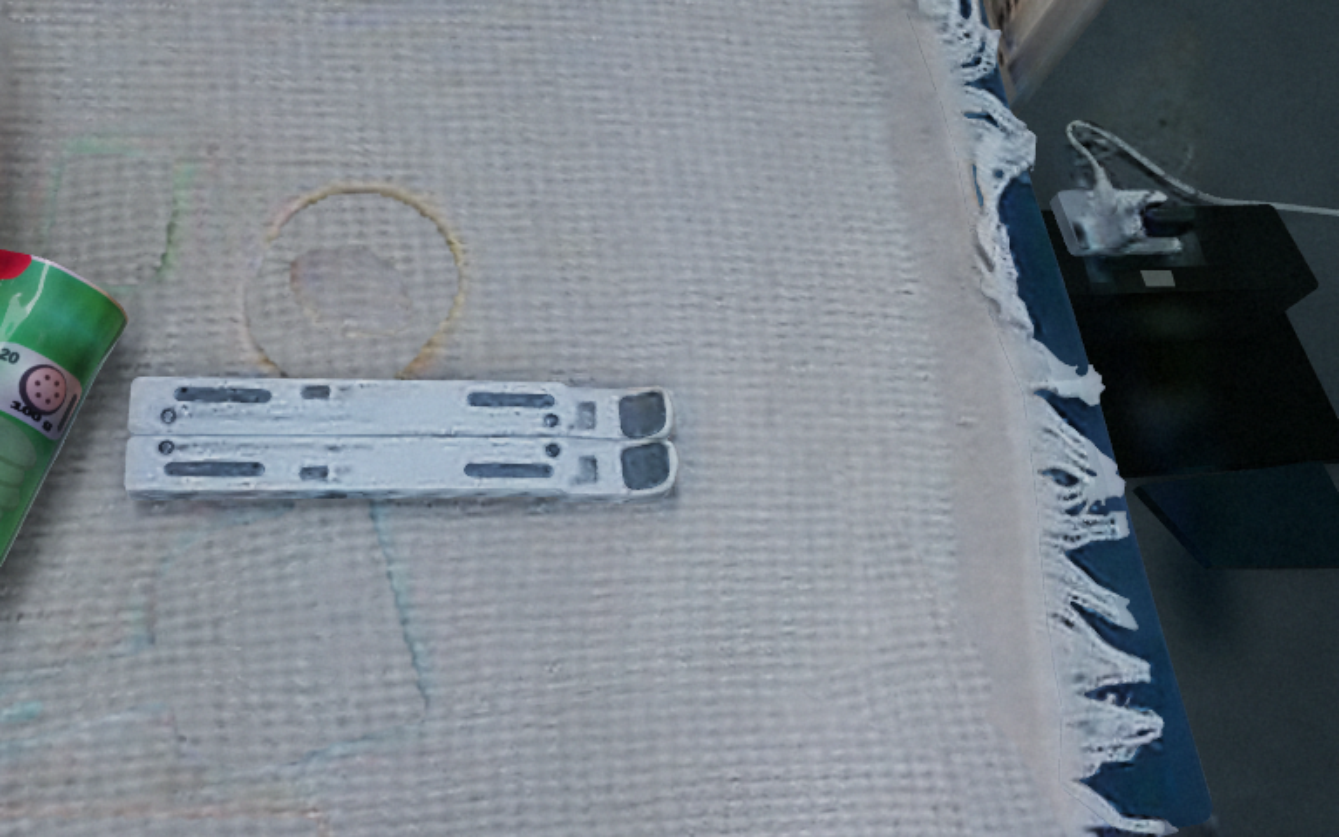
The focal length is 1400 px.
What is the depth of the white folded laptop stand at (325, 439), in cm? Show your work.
Actual size ≈ 27.8 cm
Edges: (129, 438), (671, 442)
Size in pixels = √((671 − 129)² + (442 − 438)²) = 542 px
Depth = focal length × actual size ÷ size in pixels = 1400 × 27.8 ÷ 542 = 71.8 cm
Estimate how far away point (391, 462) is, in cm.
72.2
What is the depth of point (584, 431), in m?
0.754
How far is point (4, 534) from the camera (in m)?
0.640
